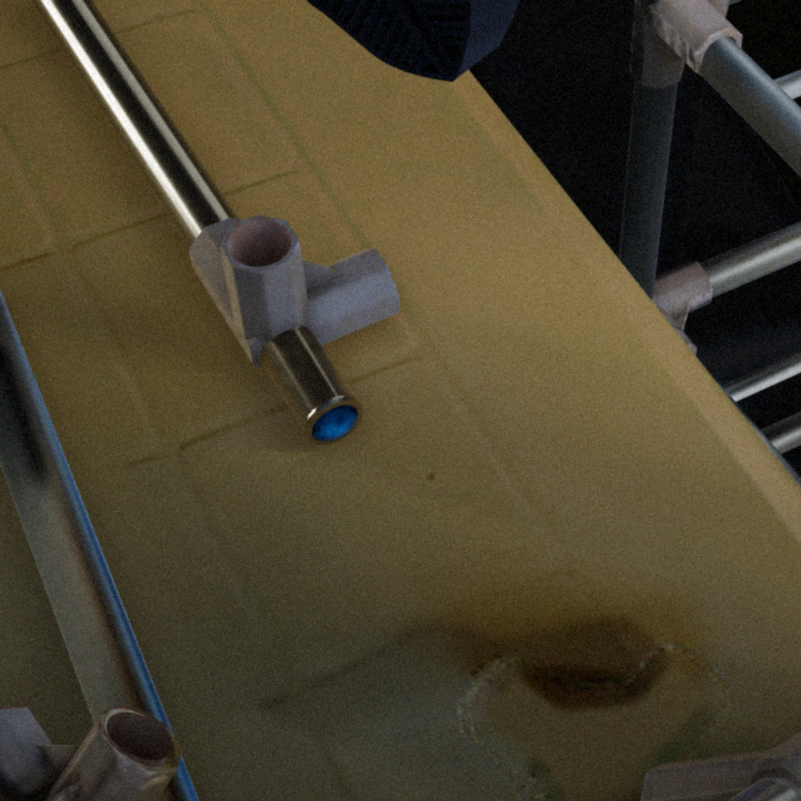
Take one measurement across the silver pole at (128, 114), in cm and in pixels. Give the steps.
Physical span ≈ 2.1 cm
Endpoints: (111, 126), (156, 96)
Apparent span = sqrt((156 - 111)^2 + (126 - 96)^2) = 54 px
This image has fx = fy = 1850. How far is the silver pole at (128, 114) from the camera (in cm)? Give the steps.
Depth = focal length * physical span / apparent span = 1850 * 2.1 / 54 = 71.9 cm
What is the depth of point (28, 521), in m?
0.612
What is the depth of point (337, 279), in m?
0.670
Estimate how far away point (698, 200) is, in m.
1.463
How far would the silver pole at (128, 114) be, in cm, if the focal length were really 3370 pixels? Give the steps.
Depth = focal length * physical span / apparent span = 3370 * 2.1 / 54 = 131.1 cm
